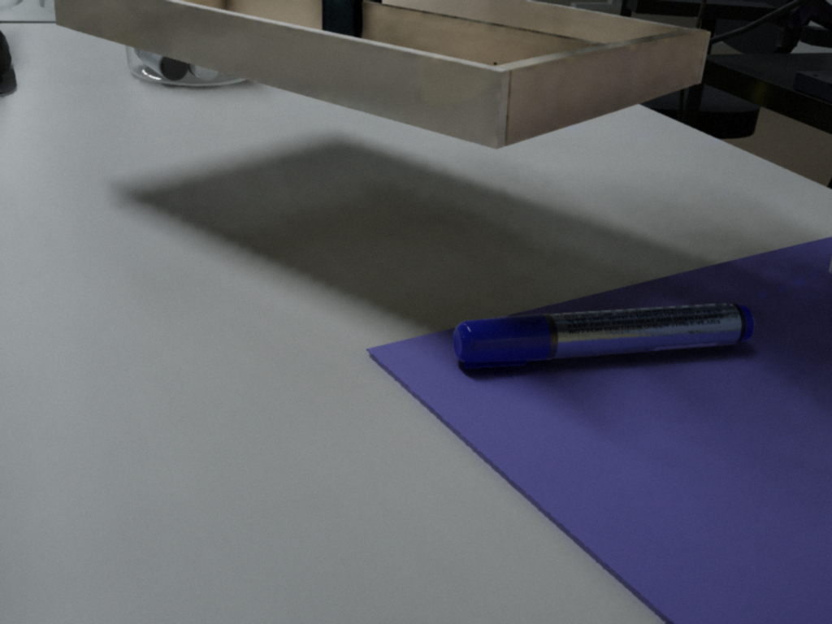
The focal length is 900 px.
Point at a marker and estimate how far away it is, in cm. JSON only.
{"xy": [678, 324], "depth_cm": 36.7}
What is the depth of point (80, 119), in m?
0.63
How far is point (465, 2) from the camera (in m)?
0.52
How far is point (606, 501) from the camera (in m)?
0.29
